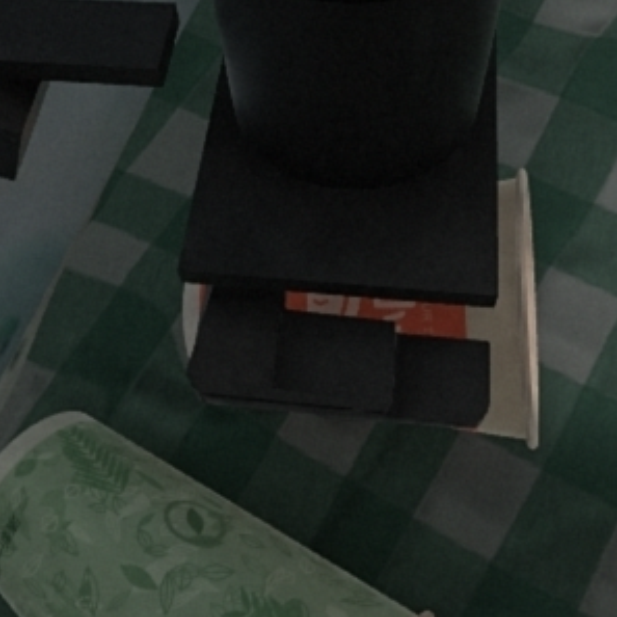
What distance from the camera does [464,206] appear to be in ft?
0.549

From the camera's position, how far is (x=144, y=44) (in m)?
0.171

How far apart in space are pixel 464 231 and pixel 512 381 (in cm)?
8.1

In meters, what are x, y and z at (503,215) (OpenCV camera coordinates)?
(0.058, -0.028, 0.237)

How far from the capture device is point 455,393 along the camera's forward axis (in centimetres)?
18.1

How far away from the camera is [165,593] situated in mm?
230

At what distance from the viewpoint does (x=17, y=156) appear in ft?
0.607

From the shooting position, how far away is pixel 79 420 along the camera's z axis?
0.282 metres

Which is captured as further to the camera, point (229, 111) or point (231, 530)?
point (231, 530)

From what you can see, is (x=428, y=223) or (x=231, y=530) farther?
(x=231, y=530)

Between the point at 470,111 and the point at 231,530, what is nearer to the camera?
the point at 470,111

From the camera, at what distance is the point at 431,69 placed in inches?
5.51

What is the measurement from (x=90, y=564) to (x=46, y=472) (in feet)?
0.115

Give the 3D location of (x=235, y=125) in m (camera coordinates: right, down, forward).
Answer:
(-0.017, -0.042, 0.179)

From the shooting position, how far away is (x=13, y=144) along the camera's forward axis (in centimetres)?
18.0

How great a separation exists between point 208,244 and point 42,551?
132 mm

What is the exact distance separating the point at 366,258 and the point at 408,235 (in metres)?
0.010

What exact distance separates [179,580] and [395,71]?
0.523 ft

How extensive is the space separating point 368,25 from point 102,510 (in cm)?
17.7

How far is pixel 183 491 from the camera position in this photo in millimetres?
260

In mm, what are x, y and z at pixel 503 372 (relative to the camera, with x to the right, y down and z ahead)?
(56, 18, 232)
